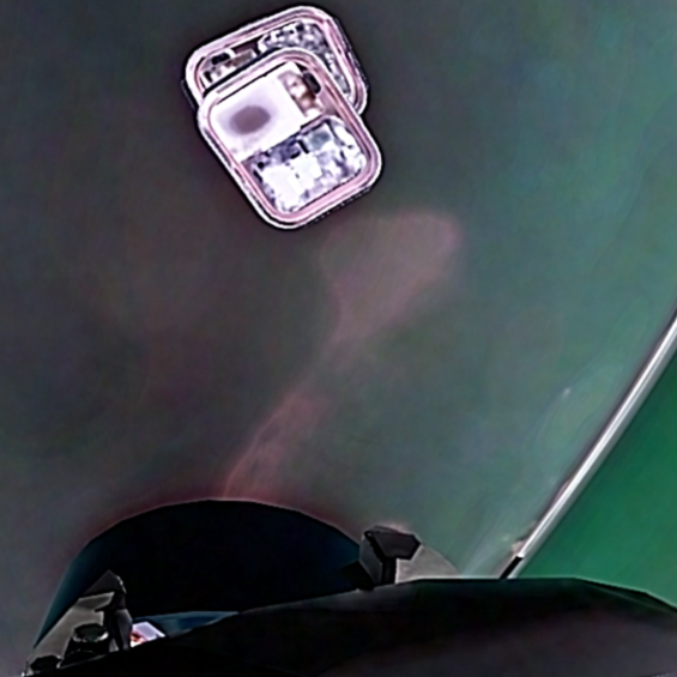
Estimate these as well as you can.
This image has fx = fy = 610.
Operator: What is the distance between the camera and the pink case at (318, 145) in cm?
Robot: 16.9 centimetres.
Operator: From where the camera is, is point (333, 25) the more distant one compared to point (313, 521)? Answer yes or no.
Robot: No.
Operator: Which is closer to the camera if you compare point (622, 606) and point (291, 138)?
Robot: Point (622, 606).
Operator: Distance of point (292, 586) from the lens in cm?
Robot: 19.2 centimetres.
